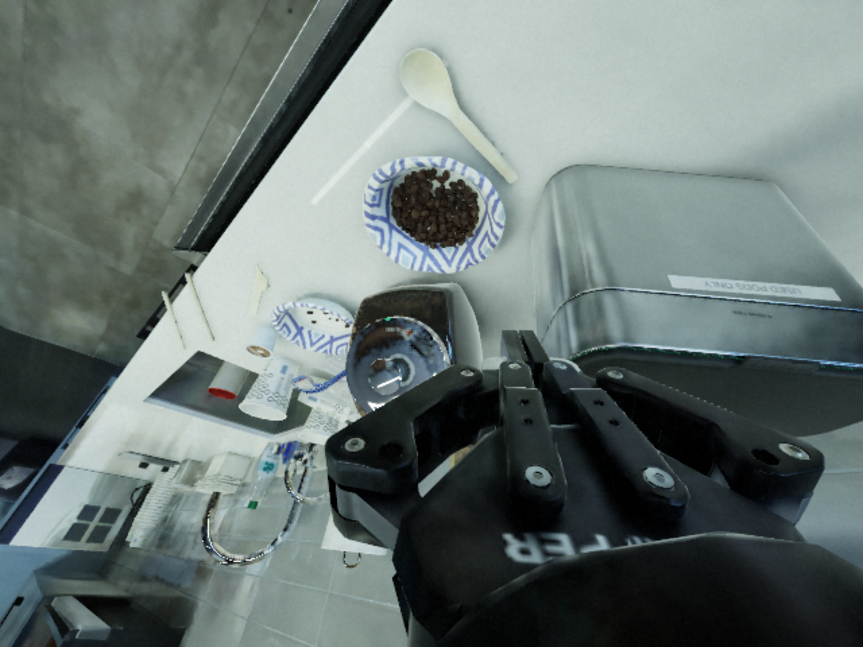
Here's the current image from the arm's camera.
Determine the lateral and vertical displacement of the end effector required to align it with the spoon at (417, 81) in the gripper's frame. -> The offset is 2.4 in to the left and 6.5 in up.
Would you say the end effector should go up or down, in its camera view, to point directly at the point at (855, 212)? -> Up.
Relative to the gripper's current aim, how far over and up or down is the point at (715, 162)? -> Shift 8.6 in to the right and 4.1 in up.
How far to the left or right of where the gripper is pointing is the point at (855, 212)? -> Should be 15.2 in to the right.
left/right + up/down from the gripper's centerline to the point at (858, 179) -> Adjust 14.1 in to the right and 3.5 in up.
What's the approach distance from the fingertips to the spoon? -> 7.2 in more.
